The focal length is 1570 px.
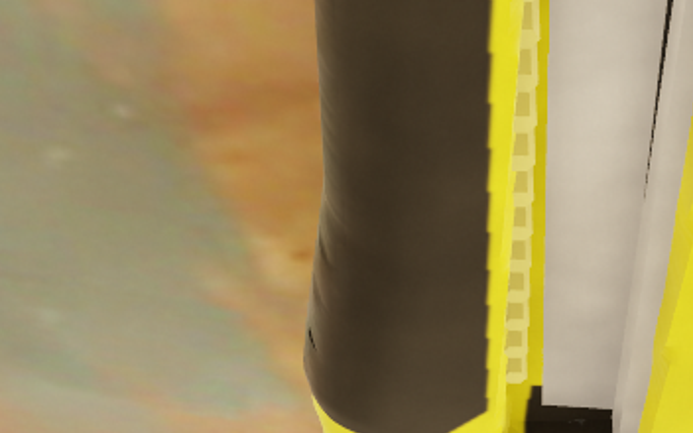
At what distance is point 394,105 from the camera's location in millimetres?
106

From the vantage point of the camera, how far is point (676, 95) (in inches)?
4.24

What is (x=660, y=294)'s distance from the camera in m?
0.129

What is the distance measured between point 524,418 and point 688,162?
0.171 feet

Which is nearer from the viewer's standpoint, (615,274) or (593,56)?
(593,56)

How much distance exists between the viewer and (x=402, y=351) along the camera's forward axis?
0.434 feet

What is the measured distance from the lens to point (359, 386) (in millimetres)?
139

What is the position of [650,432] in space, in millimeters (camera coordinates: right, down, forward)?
(28, 20, 143)

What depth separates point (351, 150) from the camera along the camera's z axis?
11.3 centimetres

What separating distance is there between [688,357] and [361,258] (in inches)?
1.17

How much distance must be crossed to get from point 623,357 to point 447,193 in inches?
1.56

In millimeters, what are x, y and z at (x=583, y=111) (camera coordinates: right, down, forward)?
(18, -8, 117)

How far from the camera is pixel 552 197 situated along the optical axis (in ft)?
0.415

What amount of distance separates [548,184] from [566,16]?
2.0cm

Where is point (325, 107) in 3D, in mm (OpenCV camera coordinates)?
(-1, -8, 113)

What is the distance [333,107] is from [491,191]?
13 millimetres

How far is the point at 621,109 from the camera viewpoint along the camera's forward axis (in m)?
0.117

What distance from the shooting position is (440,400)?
5.47 inches

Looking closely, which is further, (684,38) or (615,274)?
(615,274)
